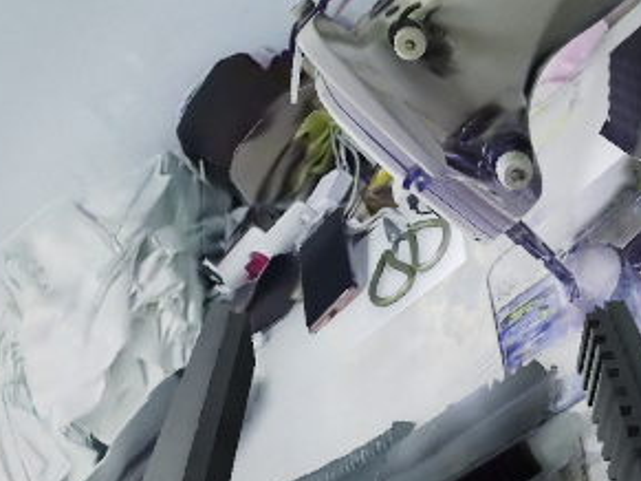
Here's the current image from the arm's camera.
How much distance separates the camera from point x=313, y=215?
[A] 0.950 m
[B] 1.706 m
[A]
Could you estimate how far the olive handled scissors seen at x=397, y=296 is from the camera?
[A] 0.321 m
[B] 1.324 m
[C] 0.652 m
[C]
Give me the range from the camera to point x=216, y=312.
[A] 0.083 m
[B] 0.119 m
[B]
